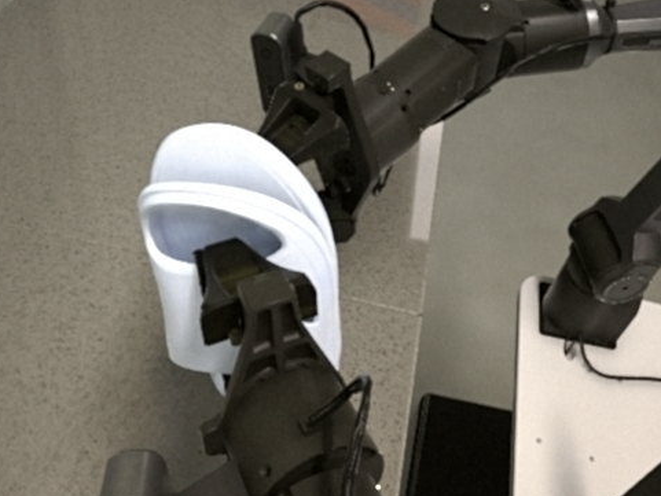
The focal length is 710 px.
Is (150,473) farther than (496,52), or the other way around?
(496,52)

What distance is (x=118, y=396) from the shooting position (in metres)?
0.625

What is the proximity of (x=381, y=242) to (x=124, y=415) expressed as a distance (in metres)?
0.317

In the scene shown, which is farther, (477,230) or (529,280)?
(477,230)

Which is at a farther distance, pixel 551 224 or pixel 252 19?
pixel 551 224

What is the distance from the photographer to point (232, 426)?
0.323m

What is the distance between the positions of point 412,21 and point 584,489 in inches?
27.28

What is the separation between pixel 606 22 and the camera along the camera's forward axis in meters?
0.507

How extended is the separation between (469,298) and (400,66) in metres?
1.407

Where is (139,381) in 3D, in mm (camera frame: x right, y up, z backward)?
(-168, -117, -636)

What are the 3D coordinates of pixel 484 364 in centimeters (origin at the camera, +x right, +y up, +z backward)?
(37.0, -27.9, -170.1)

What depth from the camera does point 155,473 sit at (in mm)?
297

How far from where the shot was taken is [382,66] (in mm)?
476

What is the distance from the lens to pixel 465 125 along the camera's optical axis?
88.99 inches

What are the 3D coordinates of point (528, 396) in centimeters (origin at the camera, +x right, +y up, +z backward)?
(22.1, -16.5, -79.1)

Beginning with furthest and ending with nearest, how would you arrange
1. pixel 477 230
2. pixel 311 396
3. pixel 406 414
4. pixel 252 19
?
pixel 477 230
pixel 252 19
pixel 406 414
pixel 311 396

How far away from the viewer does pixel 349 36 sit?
1013 millimetres

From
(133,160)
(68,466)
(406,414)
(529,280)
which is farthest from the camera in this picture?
(529,280)

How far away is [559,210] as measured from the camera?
2068 millimetres

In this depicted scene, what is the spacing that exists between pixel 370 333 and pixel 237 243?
0.347 meters

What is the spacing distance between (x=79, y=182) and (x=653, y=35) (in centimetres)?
58.1

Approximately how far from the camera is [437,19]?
0.492 metres

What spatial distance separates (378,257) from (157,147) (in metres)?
0.288
